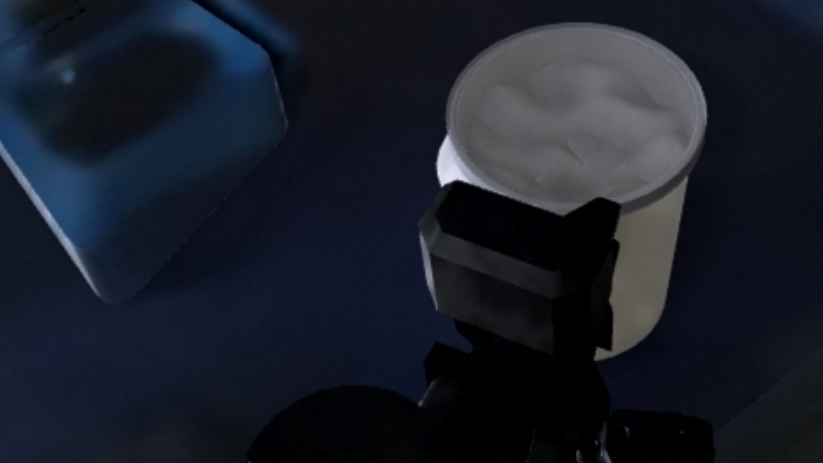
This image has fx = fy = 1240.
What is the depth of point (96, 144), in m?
0.66
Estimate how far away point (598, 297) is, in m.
0.40
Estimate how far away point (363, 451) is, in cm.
33.8
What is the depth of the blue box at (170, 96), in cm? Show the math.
Real size: about 14.8 cm
Edges: (28, 195), (251, 41)
Apparent size = sqrt((251 - 28)^2 + (195 - 41)^2) = 271 px
Distance from the camera = focal length * real size / apparent size = 1240 * 14.8 / 271 = 67.7 cm
